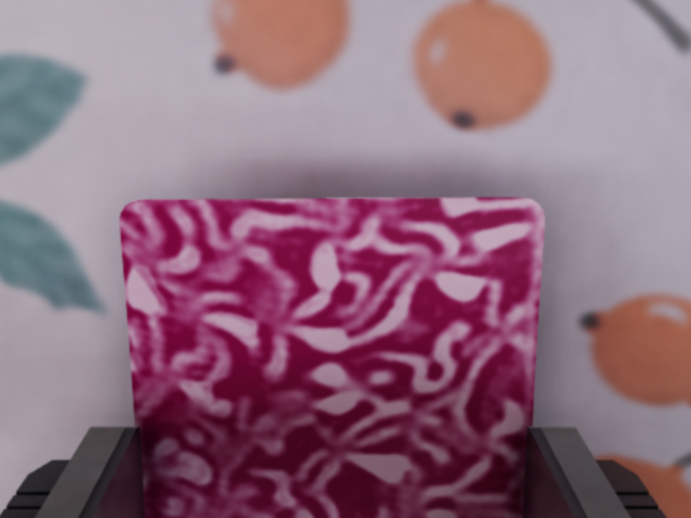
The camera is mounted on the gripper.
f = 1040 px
Quick one: depth of the spot at pixel [277, 483]? 0.152m
What is the distance between the spot at pixel [83, 79] and the spot at pixel [277, 483], measured point to point? 0.070m
Depth reading at the spot at pixel [587, 123]? 0.167m
